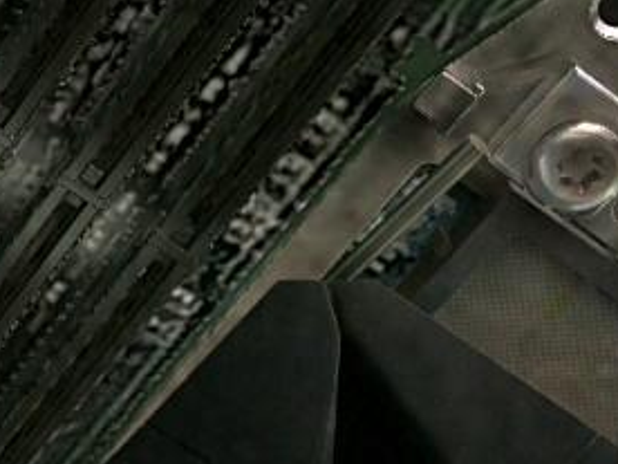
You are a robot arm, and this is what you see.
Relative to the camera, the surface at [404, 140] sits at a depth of 12.3 centimetres.
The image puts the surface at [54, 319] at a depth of 13.1 centimetres.
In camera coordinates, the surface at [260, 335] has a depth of 9.3 centimetres.
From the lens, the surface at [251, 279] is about 12.9 centimetres away.
